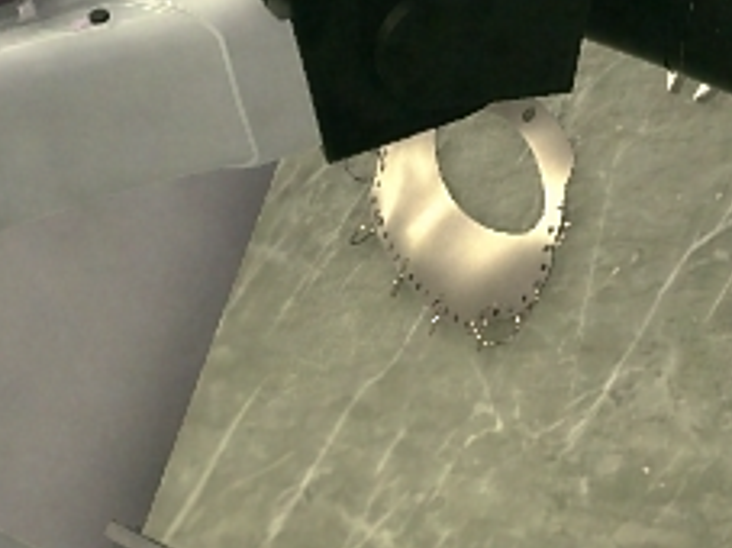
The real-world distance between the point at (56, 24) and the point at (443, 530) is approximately 410 mm.
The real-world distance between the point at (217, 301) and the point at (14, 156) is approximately 583 mm.
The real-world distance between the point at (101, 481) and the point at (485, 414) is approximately 300 mm.
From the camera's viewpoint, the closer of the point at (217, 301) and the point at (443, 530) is the point at (443, 530).
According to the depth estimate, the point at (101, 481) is 908 mm from the camera.
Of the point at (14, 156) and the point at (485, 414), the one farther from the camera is the point at (485, 414).
